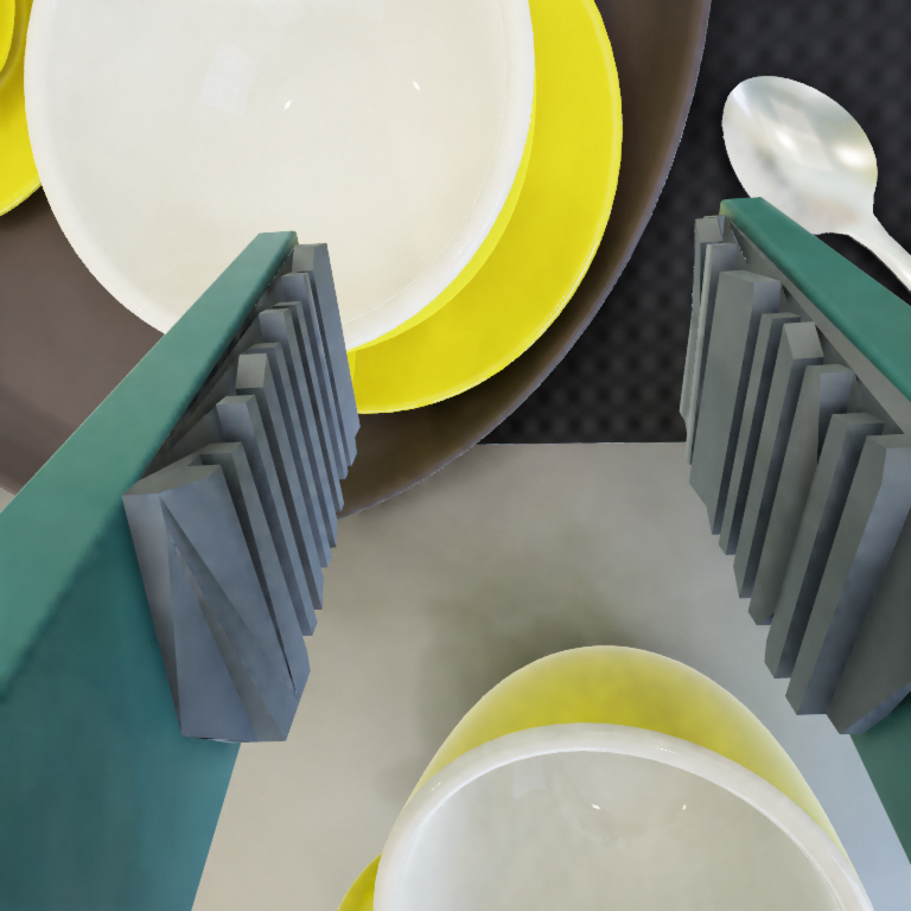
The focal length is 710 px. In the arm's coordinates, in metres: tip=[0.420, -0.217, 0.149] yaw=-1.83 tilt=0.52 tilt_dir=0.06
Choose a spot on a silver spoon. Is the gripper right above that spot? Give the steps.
Silver spoon: at (782, 154)
Where the gripper would land: (572, 339)
Offset right in the picture: about 0.049 m
Offset up in the picture: about 0.040 m
Picture right, in the arm's axes = (cos(yaw), sin(yaw)) = (cos(-1.83), sin(-1.83)) = (-0.256, -0.967)
Picture up, in the arm's axes = (-sin(yaw), cos(yaw)) = (0.967, -0.256)
Move = offset right * picture right + offset up * picture up = 0.049 * (-0.256, -0.967) + 0.040 * (0.967, -0.256) = (0.026, -0.058) m
New position = tip + move = (0.420, -0.217) + (0.026, -0.058) = (0.446, -0.275) m
Distance to move = sqrt(0.026^2 + (-0.058)^2) = 0.064 m
Lined up (within 0.02 m)? 0.064 >= 0.02, so no
